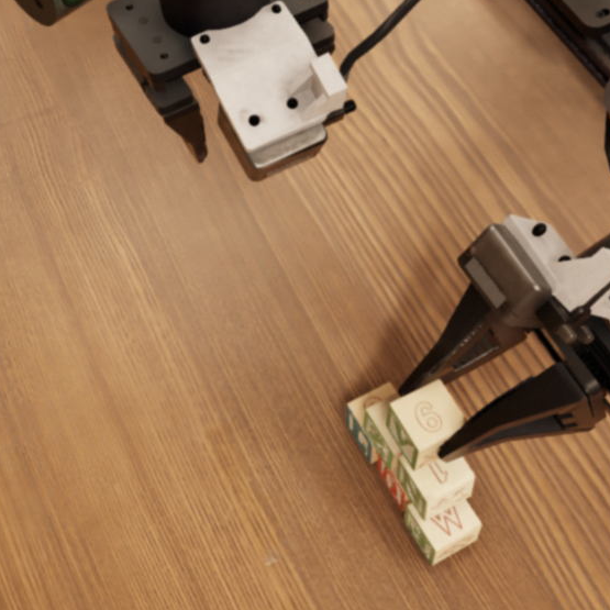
Q1. What's the camera's distance to pixel <317, 577> in mm?
A1. 595 mm

Q2. Estimate how far from the lens pixel <346, 507> is. Measure in mm.
A2. 614 mm

Q3. depth from camera for pixel <501, 476>
Measure in mm.
A3. 621 mm

Q4. Of pixel <439, 165> and pixel <9, 554>, which is a longer way from the camera?
A4. pixel <439, 165>

